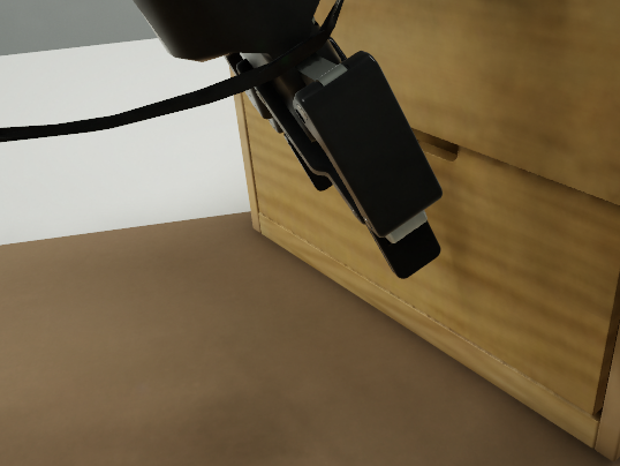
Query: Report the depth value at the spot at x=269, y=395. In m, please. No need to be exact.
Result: 0.42
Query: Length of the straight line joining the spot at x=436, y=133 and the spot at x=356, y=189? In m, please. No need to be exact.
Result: 0.15
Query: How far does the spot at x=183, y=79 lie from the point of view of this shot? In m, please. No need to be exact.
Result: 0.93
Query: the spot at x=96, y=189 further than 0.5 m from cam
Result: Yes.
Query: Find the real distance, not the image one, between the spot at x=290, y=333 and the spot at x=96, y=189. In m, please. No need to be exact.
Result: 0.31
